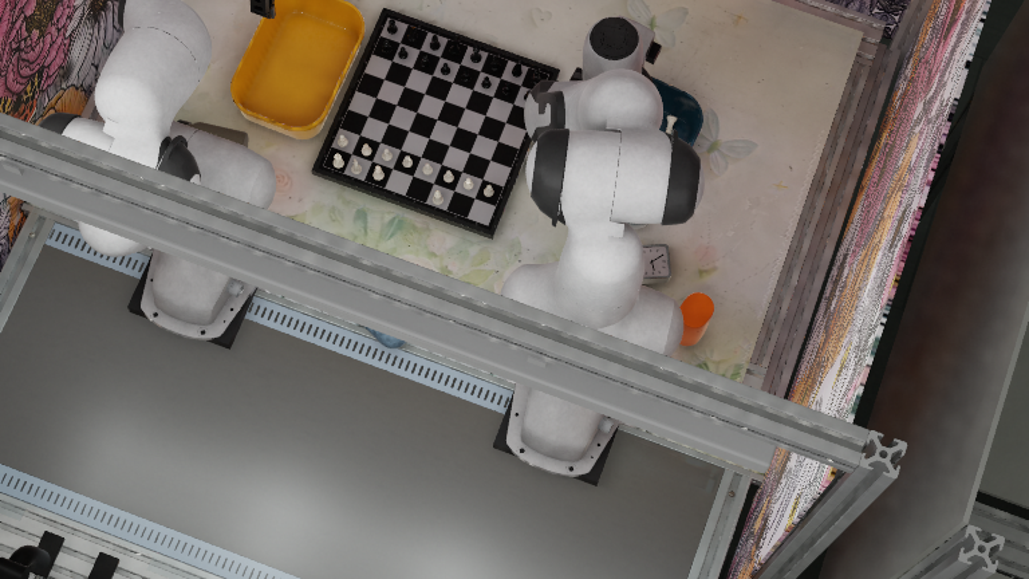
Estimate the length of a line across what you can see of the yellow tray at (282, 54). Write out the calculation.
Actual size ≈ 16.9 cm
Edges: (251, 38), (344, 82)
Apparent size = √((344 - 251)² + (82 - 38)²) = 103 px
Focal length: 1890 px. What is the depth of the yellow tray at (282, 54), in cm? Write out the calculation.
Depth = focal length · actual size / apparent size = 1890 · 16.9 / 103 = 310.1 cm
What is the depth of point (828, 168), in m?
3.11
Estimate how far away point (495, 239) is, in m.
3.03
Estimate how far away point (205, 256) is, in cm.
201.2
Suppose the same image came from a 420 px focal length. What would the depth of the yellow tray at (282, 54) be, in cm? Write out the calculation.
Depth = focal length · actual size / apparent size = 420 · 16.9 / 103 = 68.9 cm
